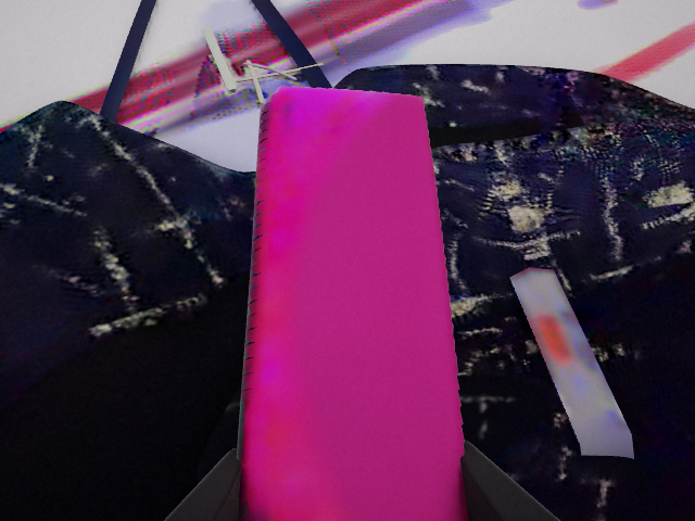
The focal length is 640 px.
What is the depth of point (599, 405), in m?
0.172
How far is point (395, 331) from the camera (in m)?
0.113
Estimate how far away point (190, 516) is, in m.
0.081
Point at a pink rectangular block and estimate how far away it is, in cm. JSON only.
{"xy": [311, 430], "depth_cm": 10.1}
